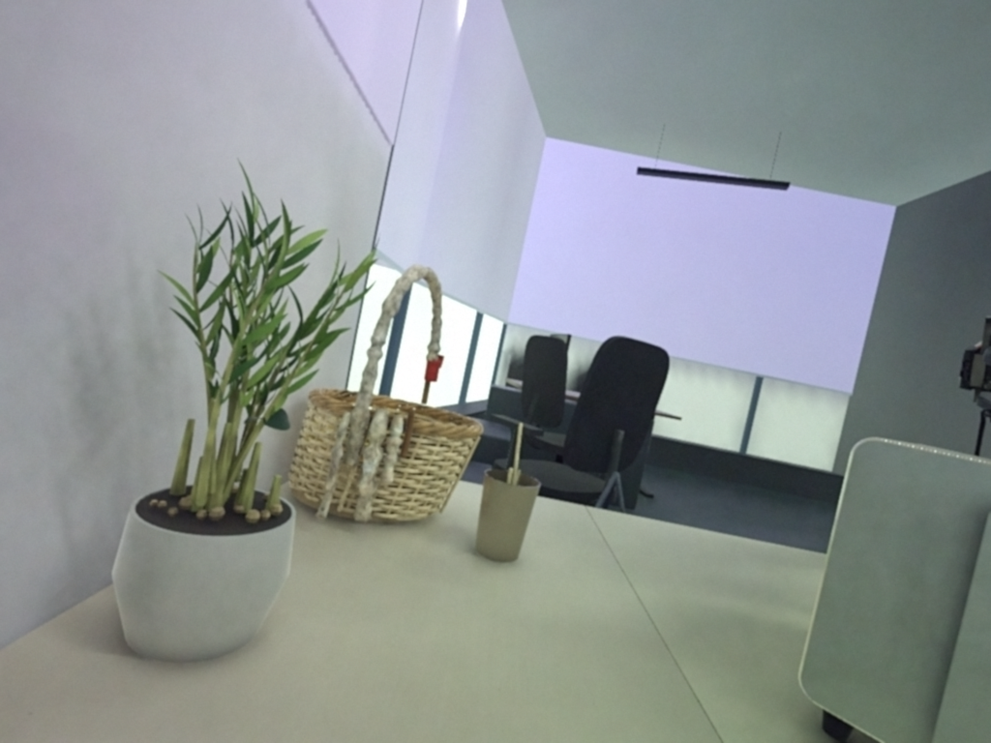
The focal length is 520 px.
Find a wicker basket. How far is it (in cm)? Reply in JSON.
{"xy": [408, 473], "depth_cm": 49.1}
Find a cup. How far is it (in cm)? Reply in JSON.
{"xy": [500, 532], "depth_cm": 46.3}
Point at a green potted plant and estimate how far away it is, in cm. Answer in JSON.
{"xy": [200, 570], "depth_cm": 25.1}
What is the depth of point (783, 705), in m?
0.334
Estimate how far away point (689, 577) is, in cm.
53.0
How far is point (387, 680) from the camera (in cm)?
28.0
